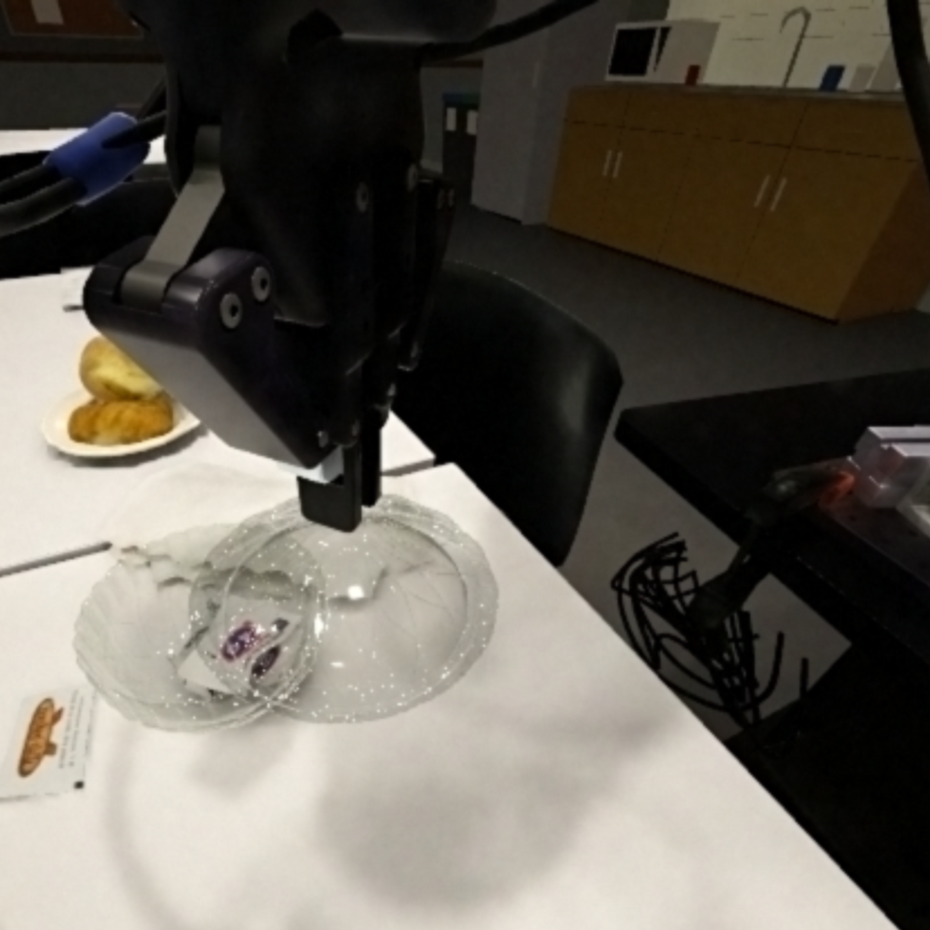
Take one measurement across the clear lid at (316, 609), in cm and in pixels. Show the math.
Real size: about 12.2 cm
Edges: (189, 613), (498, 605)
Size in pixels = sqrt((498 - 189)^2 + (613 - 605)^2) = 309 px
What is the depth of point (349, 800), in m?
0.26
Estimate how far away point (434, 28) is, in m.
0.09
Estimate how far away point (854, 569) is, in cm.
36.5
